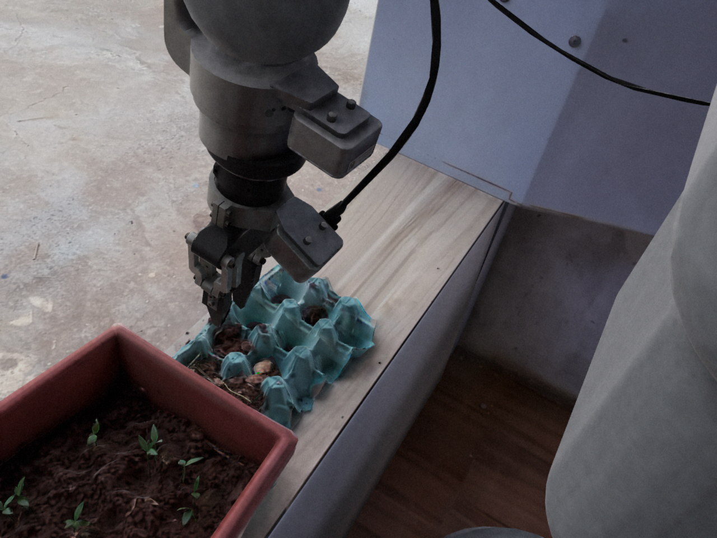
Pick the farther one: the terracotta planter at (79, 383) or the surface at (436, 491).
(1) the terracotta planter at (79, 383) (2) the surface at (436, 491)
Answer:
2
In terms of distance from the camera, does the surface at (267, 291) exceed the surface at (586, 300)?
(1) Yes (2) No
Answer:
2
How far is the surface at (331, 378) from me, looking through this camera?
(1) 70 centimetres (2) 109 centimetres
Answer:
1
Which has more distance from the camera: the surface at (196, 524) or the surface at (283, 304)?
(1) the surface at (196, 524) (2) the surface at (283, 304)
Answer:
2
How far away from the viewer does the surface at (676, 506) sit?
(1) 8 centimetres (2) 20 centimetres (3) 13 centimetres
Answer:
2
